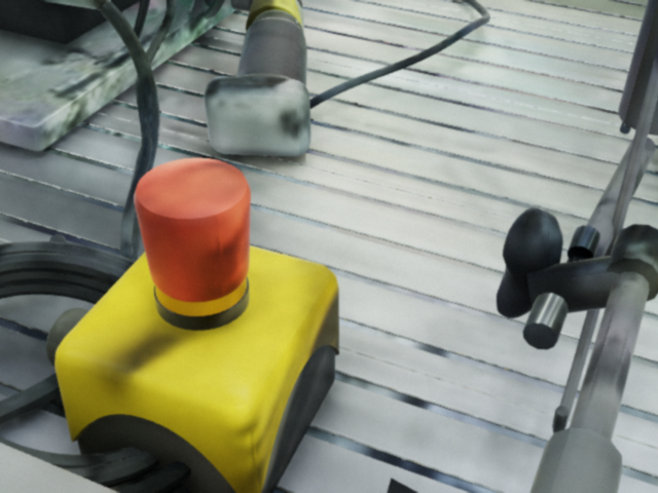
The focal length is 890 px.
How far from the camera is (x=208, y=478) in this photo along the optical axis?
0.287 metres

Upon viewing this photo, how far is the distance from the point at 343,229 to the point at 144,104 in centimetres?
12.7

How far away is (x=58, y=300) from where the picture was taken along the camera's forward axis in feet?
1.264

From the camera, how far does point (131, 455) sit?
292 millimetres

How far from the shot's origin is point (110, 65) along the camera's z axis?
523 millimetres

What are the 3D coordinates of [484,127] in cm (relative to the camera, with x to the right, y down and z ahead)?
(9.0, -6.9, 51.1)

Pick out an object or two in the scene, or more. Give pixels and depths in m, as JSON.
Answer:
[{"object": "dark gray cylinder", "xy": [279, 48], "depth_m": 0.499}, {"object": "emergency stop button", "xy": [228, 375], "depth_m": 0.270}]

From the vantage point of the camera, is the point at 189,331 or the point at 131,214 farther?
the point at 131,214

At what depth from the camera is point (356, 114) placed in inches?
20.52

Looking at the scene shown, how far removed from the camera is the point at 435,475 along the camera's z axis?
12.36 inches

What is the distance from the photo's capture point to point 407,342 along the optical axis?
0.368 m

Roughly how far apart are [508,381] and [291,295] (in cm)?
10.4

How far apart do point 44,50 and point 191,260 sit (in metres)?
0.328

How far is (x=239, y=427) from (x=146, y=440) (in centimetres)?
4.0

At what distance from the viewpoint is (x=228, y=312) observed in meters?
0.284

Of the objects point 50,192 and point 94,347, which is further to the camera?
point 50,192

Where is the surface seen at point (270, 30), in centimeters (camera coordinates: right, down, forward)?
(-3.4, -12.7, 52.0)

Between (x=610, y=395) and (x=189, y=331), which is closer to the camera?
(x=610, y=395)
